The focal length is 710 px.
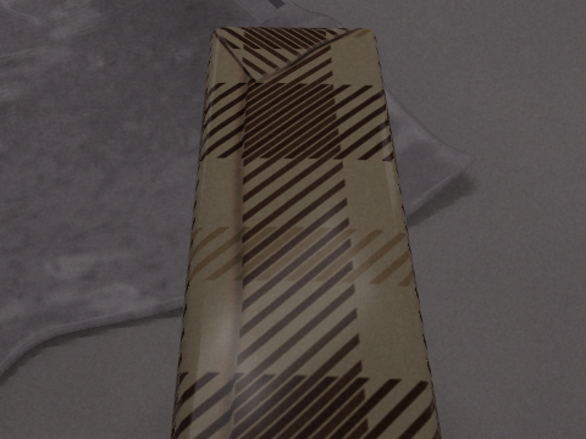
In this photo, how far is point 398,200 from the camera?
0.341 feet

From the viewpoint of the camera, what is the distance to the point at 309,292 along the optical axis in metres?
0.092

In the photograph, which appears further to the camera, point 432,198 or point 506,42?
point 506,42

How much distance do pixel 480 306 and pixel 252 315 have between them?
0.141 metres

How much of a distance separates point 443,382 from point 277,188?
11.7cm

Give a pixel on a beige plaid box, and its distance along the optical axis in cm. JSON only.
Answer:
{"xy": [302, 162], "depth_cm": 10.7}

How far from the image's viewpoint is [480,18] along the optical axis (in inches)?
12.19

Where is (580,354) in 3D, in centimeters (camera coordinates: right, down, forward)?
(8.3, 3.9, 20.7)

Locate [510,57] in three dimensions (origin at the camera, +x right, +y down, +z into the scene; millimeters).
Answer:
(89, -66, 293)

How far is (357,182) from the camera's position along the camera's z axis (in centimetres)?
10.5

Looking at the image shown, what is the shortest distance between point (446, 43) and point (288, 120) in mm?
204

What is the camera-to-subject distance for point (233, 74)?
0.395ft

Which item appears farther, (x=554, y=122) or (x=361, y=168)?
(x=554, y=122)

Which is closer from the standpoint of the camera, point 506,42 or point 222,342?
point 222,342

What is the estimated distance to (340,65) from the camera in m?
0.122

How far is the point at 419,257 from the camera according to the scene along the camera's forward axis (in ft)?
0.744

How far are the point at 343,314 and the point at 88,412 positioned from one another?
0.124 meters

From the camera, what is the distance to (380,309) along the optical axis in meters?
0.091
